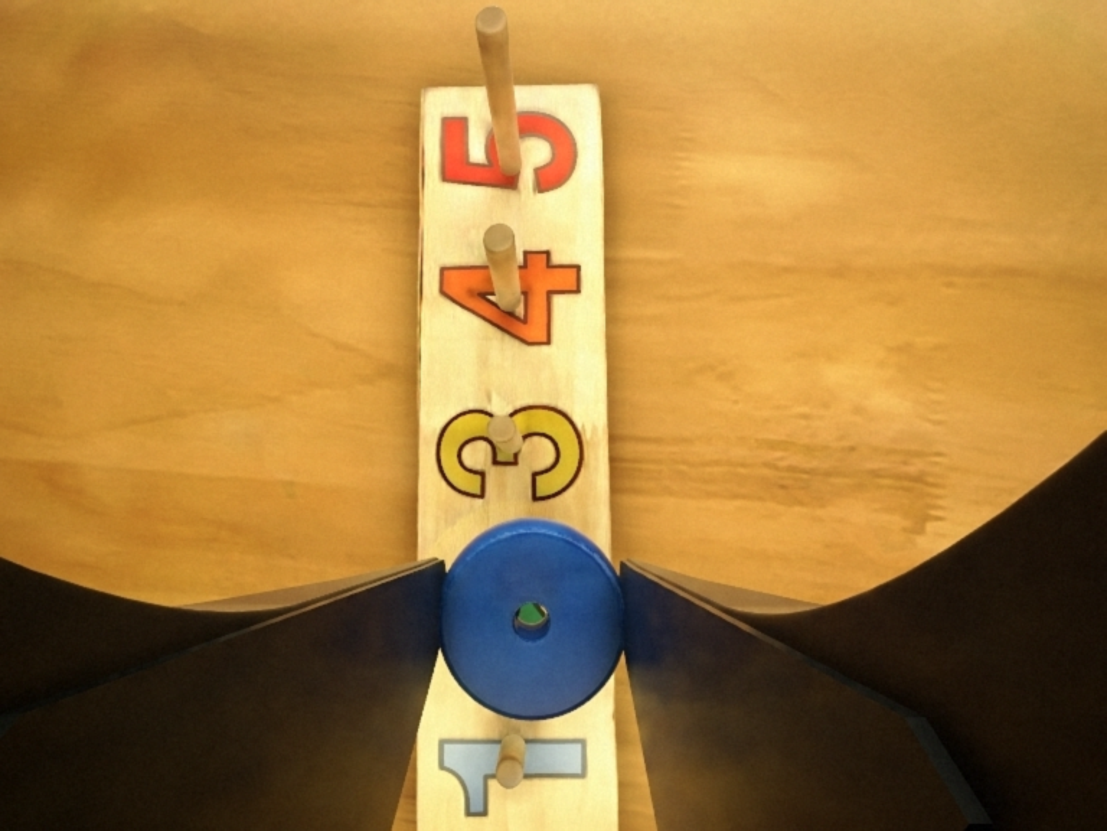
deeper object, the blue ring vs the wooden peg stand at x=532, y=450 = wooden peg stand
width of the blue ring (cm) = 3.6
